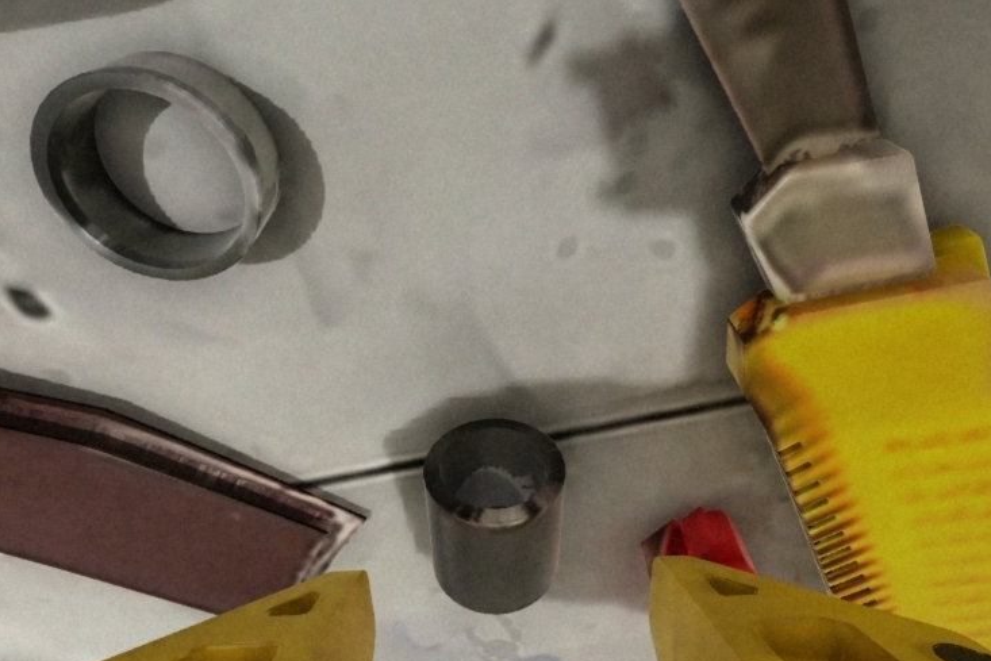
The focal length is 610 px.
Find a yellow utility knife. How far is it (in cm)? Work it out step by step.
Location: (890, 396)
Endpoints: (727, 326), (988, 265)
Apparent span = √((988 - 727)² + (326 - 265)²) = 268 px
Physical span ≈ 4.1 cm
Depth = focal length × physical span / apparent span = 610 × 4.1 / 268 = 9.3 cm
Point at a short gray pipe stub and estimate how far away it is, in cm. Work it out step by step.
Location: (504, 552)
Endpoints: (494, 419), (494, 614)
Apparent span = 614 - 419 = 195 px
Physical span ≈ 3.5 cm
Depth = focal length × physical span / apparent span = 610 × 3.5 / 195 = 10.9 cm
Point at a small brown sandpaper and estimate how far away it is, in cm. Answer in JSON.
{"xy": [227, 525], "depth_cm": 12.3}
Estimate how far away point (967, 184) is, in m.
0.092
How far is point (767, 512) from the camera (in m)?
0.135
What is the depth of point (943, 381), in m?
0.097
